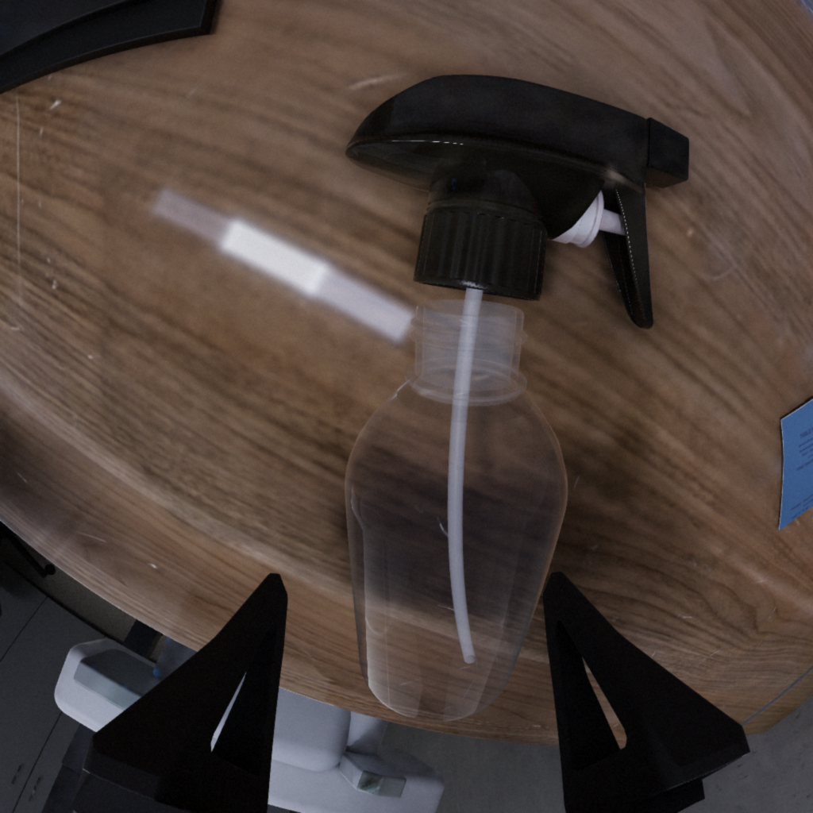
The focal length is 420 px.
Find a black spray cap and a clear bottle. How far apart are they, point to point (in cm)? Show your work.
Black spray cap: pixel (601, 160), depth ≈ 8.2 cm
Clear bottle: pixel (469, 591), depth ≈ 8.7 cm
Difference in the image plane ≈ 10.7 cm
Depth difference = 8.7 - 8.2 = 0.5 cm
Distance = √(difference in the image plane² + depth difference²) = √(10.7² + 0.5²) = 10.7 cm
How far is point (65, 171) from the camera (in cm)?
10.0
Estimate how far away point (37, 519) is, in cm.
16.5
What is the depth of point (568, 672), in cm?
9.8
